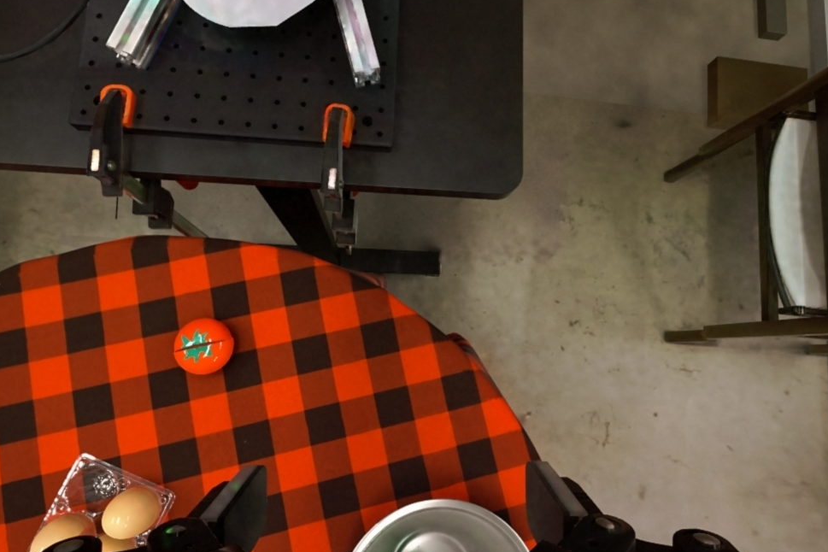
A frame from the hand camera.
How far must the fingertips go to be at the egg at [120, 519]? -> 39.7 cm.
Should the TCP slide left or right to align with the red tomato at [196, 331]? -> Left for the red tomato at [196, 331].
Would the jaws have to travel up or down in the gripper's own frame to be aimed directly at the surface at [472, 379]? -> Move the gripper down.
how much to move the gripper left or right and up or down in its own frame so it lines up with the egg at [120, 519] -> Shift 26.3 cm left and 15.2 cm down.
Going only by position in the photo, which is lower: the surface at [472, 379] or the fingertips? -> The fingertips are lower in the photo.
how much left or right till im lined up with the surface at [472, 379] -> My estimate is 7.9 cm right.
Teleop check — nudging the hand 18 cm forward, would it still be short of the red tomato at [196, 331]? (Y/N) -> Y
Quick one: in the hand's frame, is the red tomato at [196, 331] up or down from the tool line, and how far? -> You'd move 1.8 cm up.
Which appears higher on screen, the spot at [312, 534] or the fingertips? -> The fingertips are higher in the frame.
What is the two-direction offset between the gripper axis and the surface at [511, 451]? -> It's 12.3 cm right and 12.6 cm down.
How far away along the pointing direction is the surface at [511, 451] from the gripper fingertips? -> About 35.8 cm along the axis.
